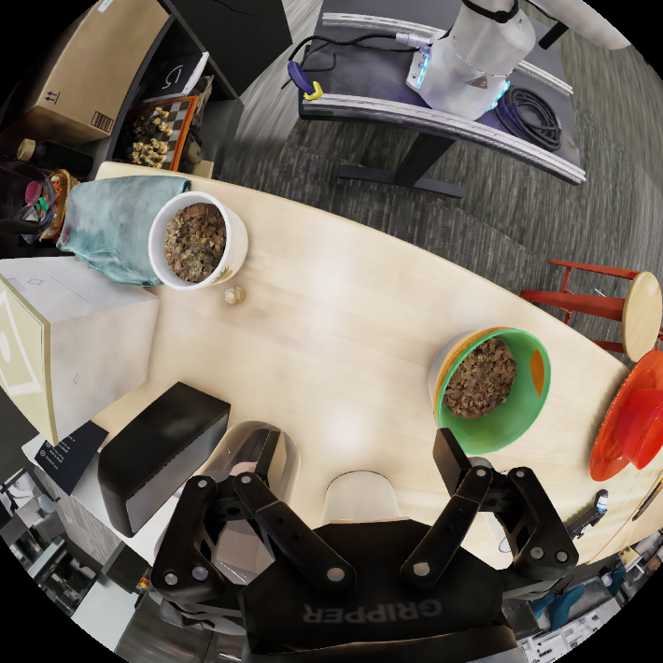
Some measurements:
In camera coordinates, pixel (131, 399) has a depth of 289 millimeters.
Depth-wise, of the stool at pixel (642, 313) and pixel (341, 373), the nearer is pixel (341, 373).
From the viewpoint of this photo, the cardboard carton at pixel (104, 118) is 374 millimeters away.
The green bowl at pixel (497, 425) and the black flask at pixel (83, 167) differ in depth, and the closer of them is the green bowl.
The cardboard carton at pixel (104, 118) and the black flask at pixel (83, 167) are 137 millimeters apart.
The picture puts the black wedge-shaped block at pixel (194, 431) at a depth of 213 millimeters.
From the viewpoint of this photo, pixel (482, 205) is 1101 millimeters away.
